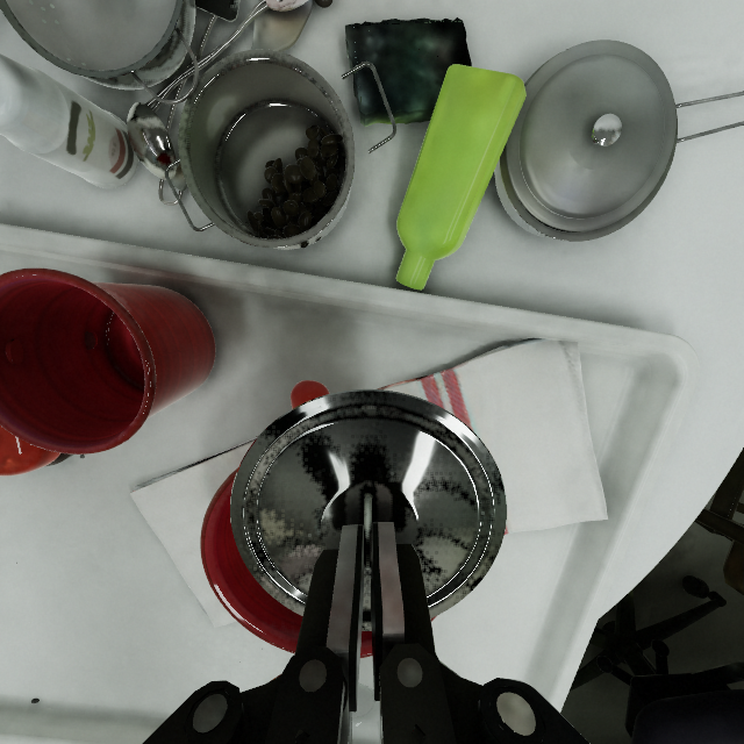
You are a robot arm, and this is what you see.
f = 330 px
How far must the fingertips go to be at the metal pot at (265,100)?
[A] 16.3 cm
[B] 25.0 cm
B
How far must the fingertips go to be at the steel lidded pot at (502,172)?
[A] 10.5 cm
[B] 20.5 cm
B
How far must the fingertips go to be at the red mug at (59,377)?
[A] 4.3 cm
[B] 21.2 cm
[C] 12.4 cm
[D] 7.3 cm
B
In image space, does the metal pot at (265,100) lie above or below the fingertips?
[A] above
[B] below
A
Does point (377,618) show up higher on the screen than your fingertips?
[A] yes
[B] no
B
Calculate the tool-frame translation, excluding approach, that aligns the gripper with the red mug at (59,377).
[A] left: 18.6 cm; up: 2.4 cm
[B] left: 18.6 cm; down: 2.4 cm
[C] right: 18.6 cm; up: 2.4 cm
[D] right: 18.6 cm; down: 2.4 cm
A
